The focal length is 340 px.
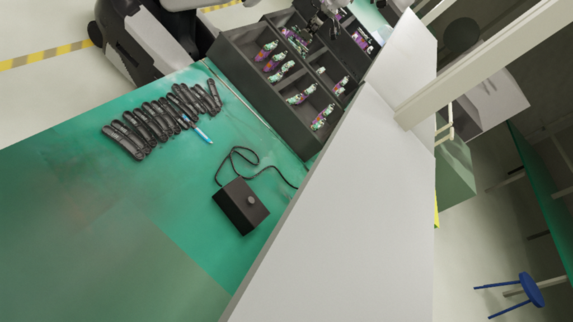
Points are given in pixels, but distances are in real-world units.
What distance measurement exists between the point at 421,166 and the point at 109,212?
0.82 metres

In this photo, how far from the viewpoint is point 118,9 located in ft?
5.39

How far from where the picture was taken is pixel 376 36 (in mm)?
2509

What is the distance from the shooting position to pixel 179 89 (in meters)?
1.07

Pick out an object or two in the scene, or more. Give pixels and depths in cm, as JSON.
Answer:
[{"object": "power supply box", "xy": [245, 217], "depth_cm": 91.1}, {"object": "cover", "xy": [169, 118], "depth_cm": 99.3}]

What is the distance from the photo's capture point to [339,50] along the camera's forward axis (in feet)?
6.05

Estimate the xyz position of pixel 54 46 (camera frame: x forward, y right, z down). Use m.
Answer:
(1.709, -1.169, -0.580)

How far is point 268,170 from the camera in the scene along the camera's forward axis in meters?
1.17

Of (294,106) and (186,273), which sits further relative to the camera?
(294,106)

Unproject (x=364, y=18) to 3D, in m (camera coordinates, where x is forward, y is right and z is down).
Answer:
(3.195, 0.736, -1.348)

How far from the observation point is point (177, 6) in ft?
5.60

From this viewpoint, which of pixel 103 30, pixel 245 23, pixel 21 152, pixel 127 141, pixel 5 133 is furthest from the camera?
pixel 245 23

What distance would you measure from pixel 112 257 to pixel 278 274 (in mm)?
439

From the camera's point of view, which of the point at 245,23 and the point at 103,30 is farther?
the point at 245,23

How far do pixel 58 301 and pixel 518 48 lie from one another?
114.2cm

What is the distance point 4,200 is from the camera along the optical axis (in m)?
0.63

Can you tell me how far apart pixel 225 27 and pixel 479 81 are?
2.38 meters

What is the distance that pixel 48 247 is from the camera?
2.103 ft
